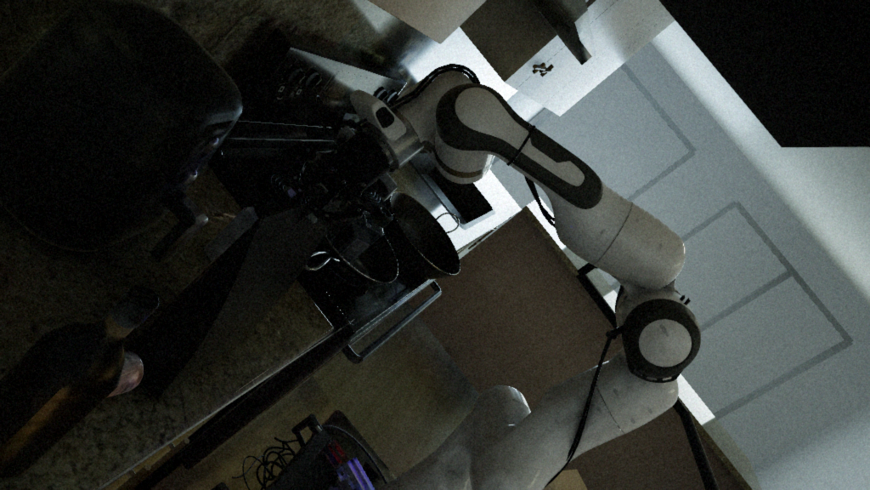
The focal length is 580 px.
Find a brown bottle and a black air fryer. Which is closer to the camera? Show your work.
Brown bottle: at (31, 413), depth ≈ 56.5 cm
Black air fryer: at (84, 122), depth ≈ 77.5 cm
Compare the depths: 56.5 < 77.5
Answer: brown bottle
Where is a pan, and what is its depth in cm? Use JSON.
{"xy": [409, 233], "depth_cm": 194.2}
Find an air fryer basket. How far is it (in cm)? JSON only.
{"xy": [126, 219], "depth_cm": 87.2}
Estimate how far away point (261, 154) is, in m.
1.54
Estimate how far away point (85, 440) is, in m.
0.74
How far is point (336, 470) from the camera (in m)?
1.14
